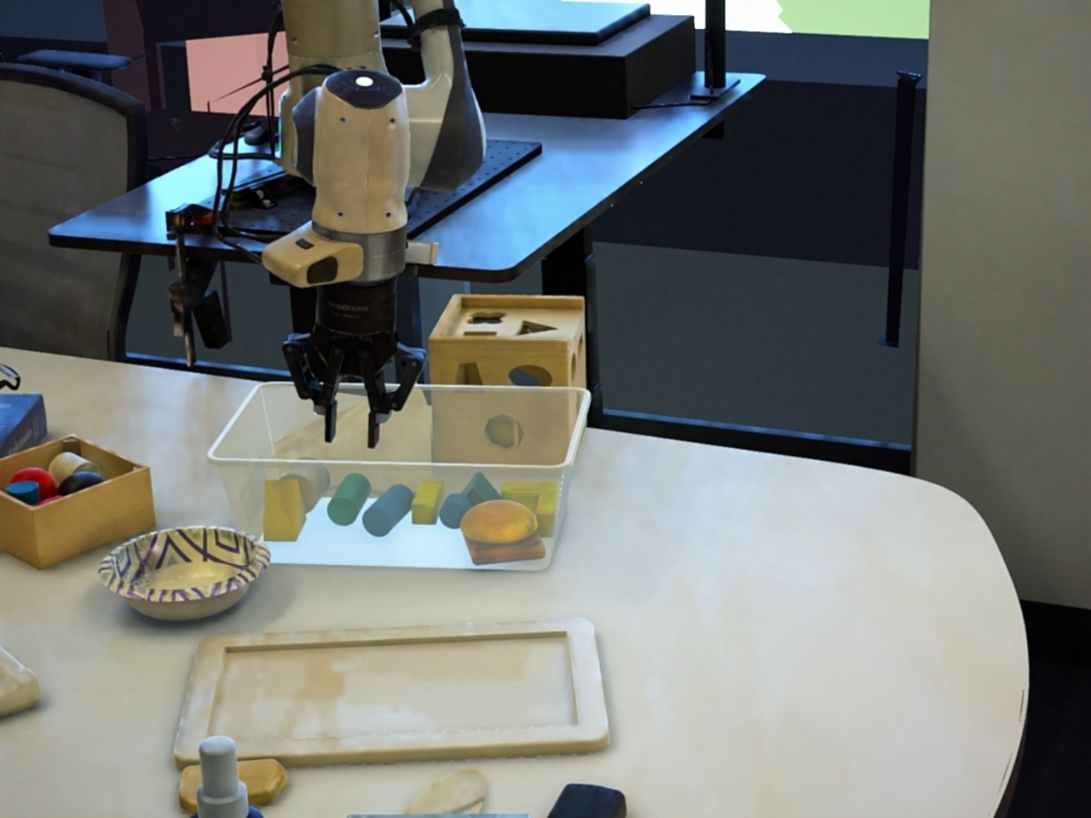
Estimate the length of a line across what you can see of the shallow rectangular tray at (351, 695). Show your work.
Real span: about 33.5 cm
Edge pixels: (184, 704), (601, 684)
Span in the image = sqrt((601 - 184)^2 + (704 - 684)^2) = 417 px
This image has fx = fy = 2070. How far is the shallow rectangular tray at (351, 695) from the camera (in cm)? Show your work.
Distance from the camera = focal length * real span / span in the image = 2070 * 33.5 / 417 = 166.3 cm
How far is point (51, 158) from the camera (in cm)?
272.8
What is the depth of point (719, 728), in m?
1.623
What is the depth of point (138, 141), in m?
2.632
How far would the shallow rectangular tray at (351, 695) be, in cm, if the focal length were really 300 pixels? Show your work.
Distance from the camera = focal length * real span / span in the image = 300 * 33.5 / 417 = 24.1 cm
